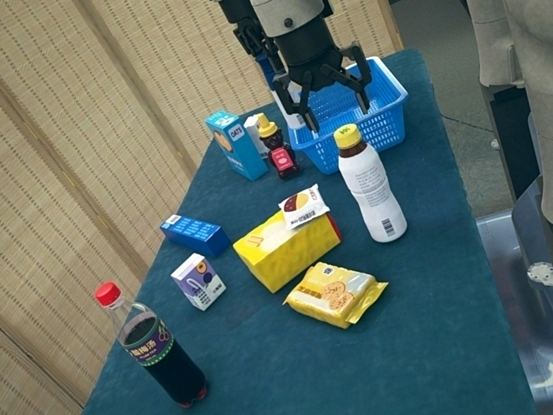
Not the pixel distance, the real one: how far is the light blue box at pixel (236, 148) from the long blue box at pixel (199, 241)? 28.4 centimeters.
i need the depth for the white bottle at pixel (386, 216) 85.5 centimeters.
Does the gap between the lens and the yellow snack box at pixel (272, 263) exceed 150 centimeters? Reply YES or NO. NO.
